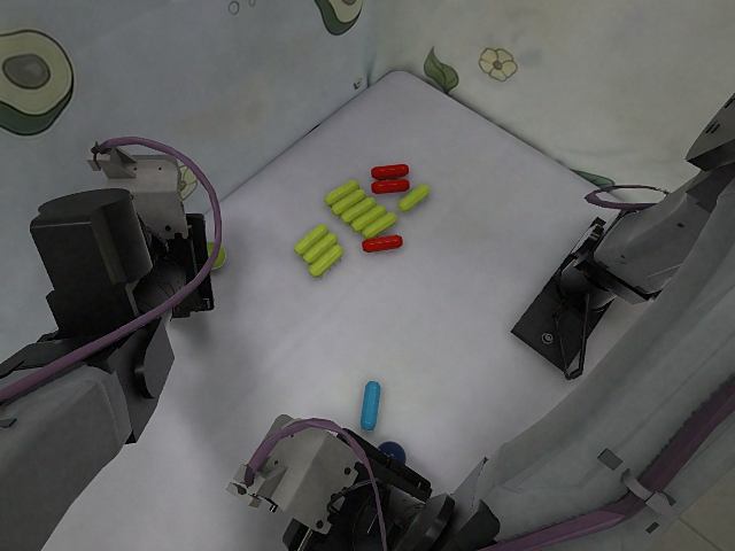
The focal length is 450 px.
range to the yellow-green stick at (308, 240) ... 22.5 in
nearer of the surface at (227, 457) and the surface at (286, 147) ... the surface at (227, 457)
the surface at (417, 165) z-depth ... 25.6 in
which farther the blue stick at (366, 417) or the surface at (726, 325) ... the blue stick at (366, 417)
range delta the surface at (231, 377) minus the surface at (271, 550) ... 2.7 in
